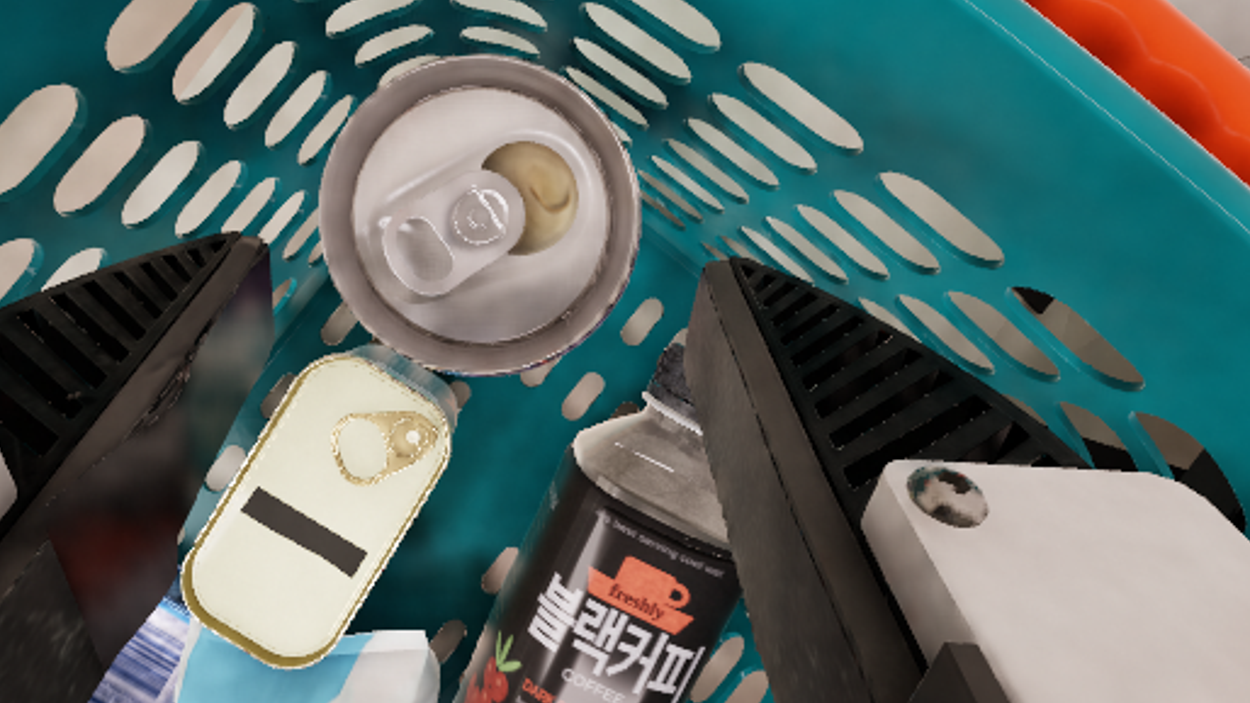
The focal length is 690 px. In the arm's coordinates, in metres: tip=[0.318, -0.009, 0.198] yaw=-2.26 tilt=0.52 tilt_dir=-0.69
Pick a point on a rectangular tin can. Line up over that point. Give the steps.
Rectangular tin can: pixel (244, 560)
Where the gripper would land: (506, 278)
Gap right in the picture ≈ -0.077 m
Gap up in the picture ≈ -0.096 m
Picture right, in the arm's axes = (cos(yaw), sin(yaw)) = (cos(-2.26), sin(-2.26)) = (-0.636, -0.772)
Picture up, in the arm's axes = (-sin(yaw), cos(yaw)) = (0.772, -0.636)
Move = gap right × picture right + gap up × picture up = -0.077 × (-0.636, -0.772) + (-0.096) × (0.772, -0.636) = (-0.025, 0.120) m
Goal = tip + move = (0.318, -0.009) + (-0.025, 0.120) = (0.293, 0.111) m
Distance to move = √((-0.025)² + 0.120²) = 0.123 m
Lined up before moving (within 0.02 m)? 0.123 ≥ 0.02, so no
